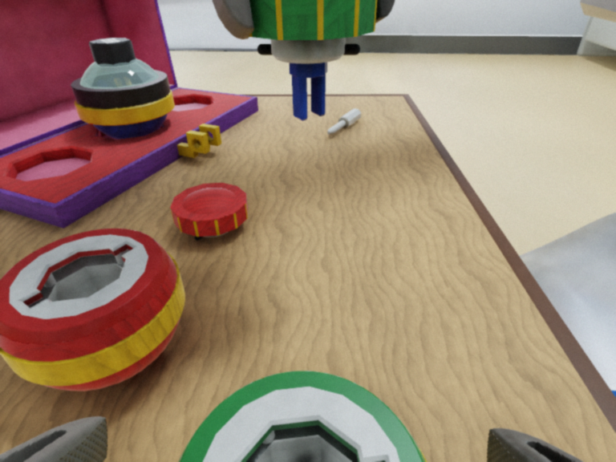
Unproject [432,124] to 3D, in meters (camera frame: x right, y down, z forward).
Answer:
(0.403, -0.343, 1.228)

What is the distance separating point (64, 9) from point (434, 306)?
0.471m

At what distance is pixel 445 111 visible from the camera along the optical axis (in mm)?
1338

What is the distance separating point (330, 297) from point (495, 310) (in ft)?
0.264

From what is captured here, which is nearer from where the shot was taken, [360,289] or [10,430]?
[10,430]

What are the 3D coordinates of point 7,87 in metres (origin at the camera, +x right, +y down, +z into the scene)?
(-0.289, -0.138, 0.366)

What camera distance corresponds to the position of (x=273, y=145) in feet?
1.162

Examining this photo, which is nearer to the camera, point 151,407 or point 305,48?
point 305,48

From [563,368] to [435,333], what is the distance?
0.051 m

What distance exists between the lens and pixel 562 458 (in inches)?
3.01

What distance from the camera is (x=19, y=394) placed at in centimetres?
15.1

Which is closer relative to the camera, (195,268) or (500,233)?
(195,268)

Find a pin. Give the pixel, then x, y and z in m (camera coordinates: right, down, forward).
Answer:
[354,117], at (0.047, -0.116, 0.390)

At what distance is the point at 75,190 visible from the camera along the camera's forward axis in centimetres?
25.4

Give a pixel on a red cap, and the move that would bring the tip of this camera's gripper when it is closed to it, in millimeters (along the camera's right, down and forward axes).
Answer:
(200, 201), offset (-61, -69, 136)

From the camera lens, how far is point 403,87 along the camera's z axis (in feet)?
5.212

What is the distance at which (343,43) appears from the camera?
129mm

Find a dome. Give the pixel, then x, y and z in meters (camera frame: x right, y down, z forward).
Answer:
(114, 86), at (-0.154, -0.115, 0.303)

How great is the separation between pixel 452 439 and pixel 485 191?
0.833 metres

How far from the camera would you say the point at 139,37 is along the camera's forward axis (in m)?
0.443

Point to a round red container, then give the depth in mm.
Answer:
(123, 310), 125 mm
